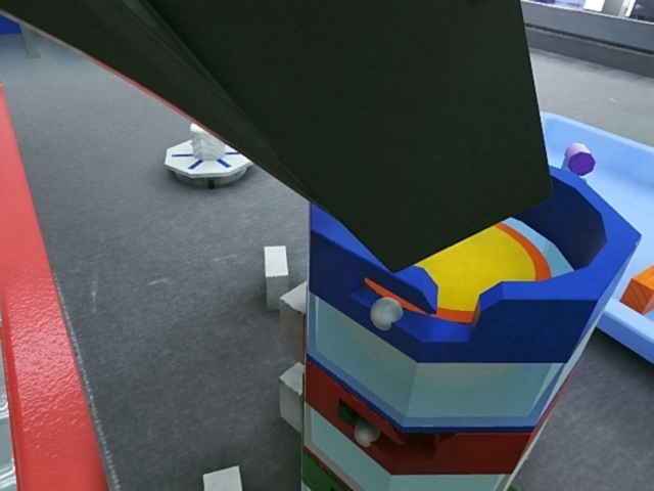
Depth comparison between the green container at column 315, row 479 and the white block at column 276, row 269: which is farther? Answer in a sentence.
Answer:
The white block is further.
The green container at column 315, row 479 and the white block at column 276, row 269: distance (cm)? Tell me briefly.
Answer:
About 13.8 centimeters.
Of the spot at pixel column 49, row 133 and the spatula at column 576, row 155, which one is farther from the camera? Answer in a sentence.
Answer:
The more distant is the spot at pixel column 49, row 133.
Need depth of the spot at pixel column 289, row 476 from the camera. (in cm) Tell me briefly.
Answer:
Roughly 19.8 centimeters from the viewpoint.
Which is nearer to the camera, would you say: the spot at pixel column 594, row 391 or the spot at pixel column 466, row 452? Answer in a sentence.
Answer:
The spot at pixel column 466, row 452 is nearer the lens.
